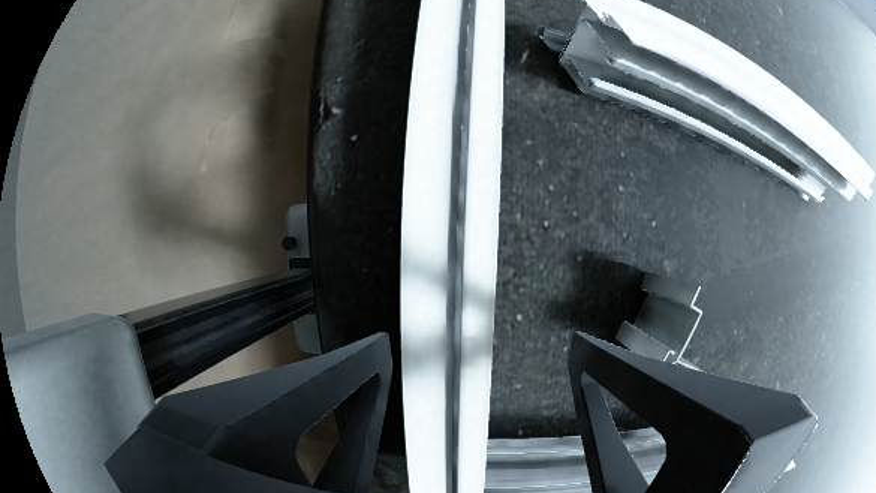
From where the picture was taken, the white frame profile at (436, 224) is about 128 mm away.
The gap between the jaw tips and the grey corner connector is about 127 mm.
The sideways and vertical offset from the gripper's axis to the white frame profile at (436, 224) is 17 mm to the left and 34 mm up.
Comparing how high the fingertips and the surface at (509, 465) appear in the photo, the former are higher.
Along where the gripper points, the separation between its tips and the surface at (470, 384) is 12 mm.
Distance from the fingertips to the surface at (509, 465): 140 mm.
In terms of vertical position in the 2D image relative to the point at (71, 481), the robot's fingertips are further up.
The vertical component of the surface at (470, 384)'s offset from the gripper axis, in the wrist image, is 25 mm down.
